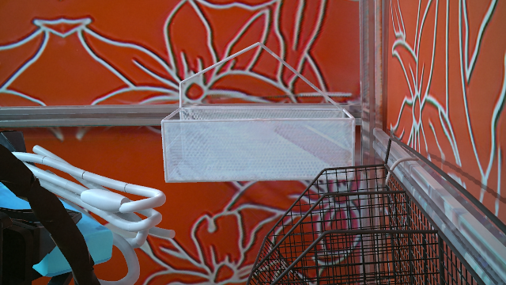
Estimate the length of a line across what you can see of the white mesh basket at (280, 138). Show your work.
Physical size ≈ 25.9 cm
Opposite edges: (170, 113), (346, 110)
Size in the image = sqrt((346 - 170)^2 + (113 - 110)^2) = 176 px
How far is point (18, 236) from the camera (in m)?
0.288
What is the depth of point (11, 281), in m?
0.289
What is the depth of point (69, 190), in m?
0.440
